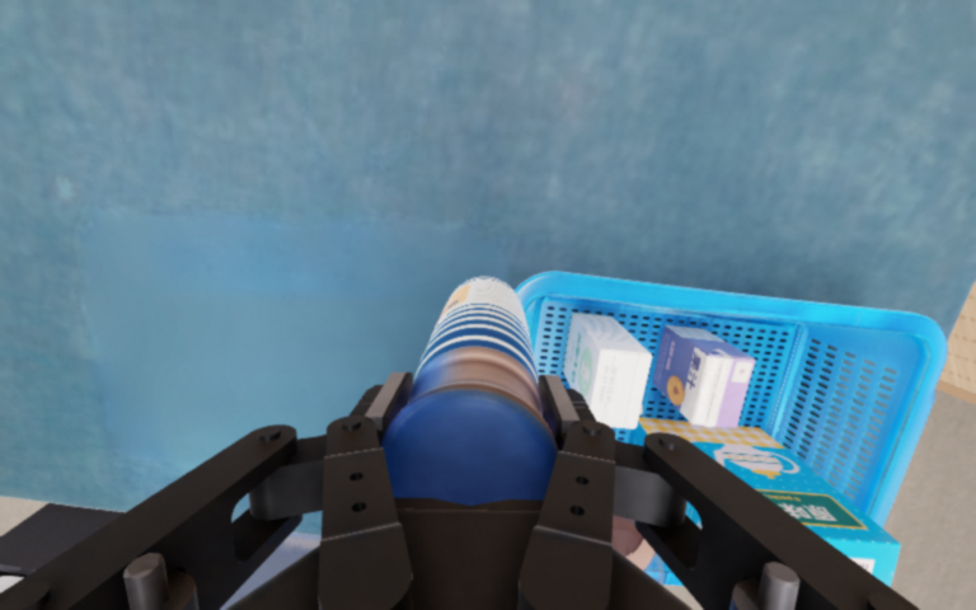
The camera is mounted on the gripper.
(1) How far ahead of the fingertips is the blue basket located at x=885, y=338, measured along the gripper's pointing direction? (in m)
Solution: About 0.200m
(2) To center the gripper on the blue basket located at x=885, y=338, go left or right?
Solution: Right
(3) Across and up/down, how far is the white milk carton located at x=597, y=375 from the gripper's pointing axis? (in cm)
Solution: Right by 9.1cm; down by 5.7cm
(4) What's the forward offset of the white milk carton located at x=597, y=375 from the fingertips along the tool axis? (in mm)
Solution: About 167mm
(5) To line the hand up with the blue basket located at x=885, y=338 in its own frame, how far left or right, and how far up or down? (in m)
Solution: Right by 0.341m; down by 0.039m
